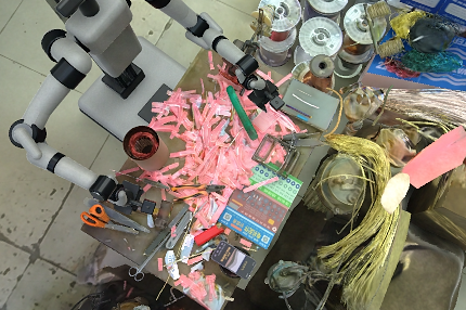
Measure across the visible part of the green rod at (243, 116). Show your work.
Physical size ~ 24.0 cm
Endpoints: (227, 86), (255, 139)
Size in pixels = sqrt((255 - 227)**2 + (139 - 86)**2) = 60 px
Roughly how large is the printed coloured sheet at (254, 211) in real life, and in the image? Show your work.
Physical size ~ 26.2 cm
Endpoints: (242, 235), (275, 173)
Size in pixels = sqrt((275 - 242)**2 + (235 - 173)**2) = 70 px
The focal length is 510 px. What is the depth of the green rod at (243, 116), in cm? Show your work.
Depth = focal length * physical size / size in pixels = 510 * 24.0 / 60 = 204.0 cm
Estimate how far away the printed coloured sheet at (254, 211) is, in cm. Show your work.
Depth = focal length * physical size / size in pixels = 510 * 26.2 / 70 = 190.9 cm
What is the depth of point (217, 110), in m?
2.006
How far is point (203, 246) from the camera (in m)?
1.855
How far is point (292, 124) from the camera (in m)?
2.004
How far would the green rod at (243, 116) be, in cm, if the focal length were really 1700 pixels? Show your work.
Depth = focal length * physical size / size in pixels = 1700 * 24.0 / 60 = 680.0 cm
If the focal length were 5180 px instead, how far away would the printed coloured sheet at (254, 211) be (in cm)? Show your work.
Depth = focal length * physical size / size in pixels = 5180 * 26.2 / 70 = 1938.8 cm
